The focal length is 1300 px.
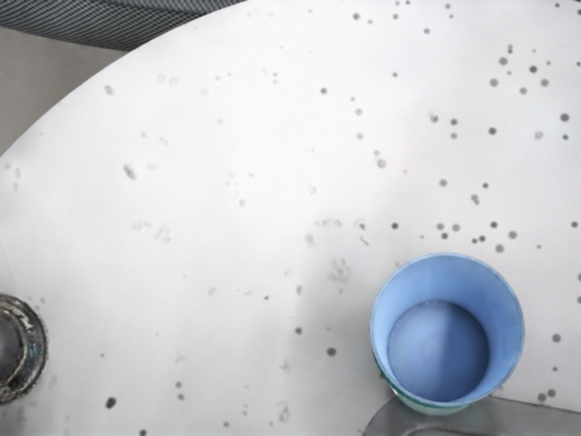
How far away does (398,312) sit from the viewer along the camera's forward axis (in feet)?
1.509

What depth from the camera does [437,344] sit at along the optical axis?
18.36 inches

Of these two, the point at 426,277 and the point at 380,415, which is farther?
the point at 380,415

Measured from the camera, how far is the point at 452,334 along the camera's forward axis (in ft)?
1.531

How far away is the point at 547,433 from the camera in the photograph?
48.3 centimetres

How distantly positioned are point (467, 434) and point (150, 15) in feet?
0.859

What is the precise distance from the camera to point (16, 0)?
2.107 ft

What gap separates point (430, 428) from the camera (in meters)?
0.488

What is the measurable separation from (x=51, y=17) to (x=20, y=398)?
0.720 ft

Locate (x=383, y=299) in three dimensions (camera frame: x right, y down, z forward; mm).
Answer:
(30, 26, 416)

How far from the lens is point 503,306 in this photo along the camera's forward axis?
42.1cm

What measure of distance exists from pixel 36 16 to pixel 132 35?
0.050 m

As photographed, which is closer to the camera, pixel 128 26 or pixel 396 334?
pixel 396 334

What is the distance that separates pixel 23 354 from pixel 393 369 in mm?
143

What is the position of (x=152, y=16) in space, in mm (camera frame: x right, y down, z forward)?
(-66, -97, 625)

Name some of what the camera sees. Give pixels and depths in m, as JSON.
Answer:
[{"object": "blue cup", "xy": [458, 341], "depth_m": 0.466}]

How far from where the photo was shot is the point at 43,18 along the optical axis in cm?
64.6

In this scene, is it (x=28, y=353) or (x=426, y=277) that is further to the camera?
(x=28, y=353)
